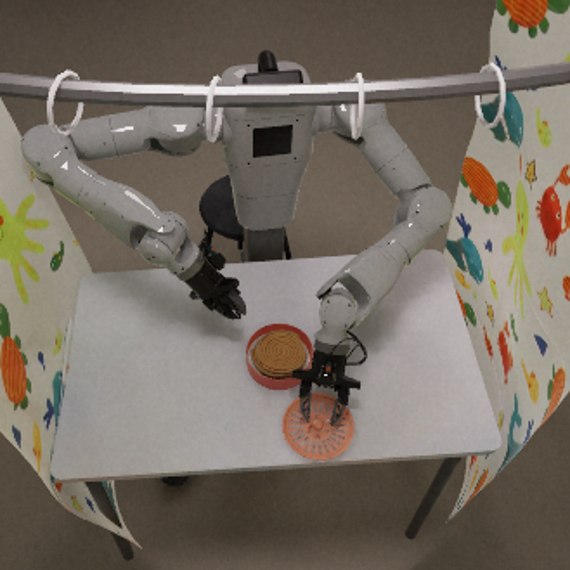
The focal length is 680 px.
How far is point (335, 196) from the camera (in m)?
3.029
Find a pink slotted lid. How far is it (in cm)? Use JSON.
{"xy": [319, 427], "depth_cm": 151.7}
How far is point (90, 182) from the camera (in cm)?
142.6
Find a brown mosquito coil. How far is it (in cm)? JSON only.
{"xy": [285, 349], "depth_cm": 161.4}
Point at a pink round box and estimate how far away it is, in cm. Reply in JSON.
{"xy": [257, 378], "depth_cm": 158.9}
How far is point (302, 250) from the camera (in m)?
2.833
